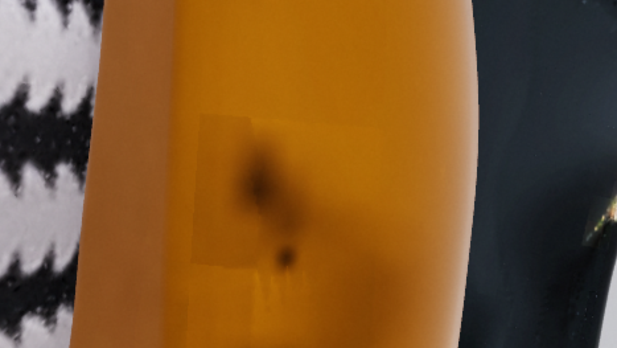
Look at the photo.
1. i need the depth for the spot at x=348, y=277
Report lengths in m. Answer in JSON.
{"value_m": 0.206}
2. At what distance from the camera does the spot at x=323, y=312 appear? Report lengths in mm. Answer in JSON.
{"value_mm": 202}
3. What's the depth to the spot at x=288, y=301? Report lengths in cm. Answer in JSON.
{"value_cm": 19.6}
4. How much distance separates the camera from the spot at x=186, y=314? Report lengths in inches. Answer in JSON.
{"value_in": 7.6}
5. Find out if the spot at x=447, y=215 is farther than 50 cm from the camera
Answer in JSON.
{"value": false}
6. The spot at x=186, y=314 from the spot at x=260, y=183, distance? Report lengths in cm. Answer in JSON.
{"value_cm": 4.2}
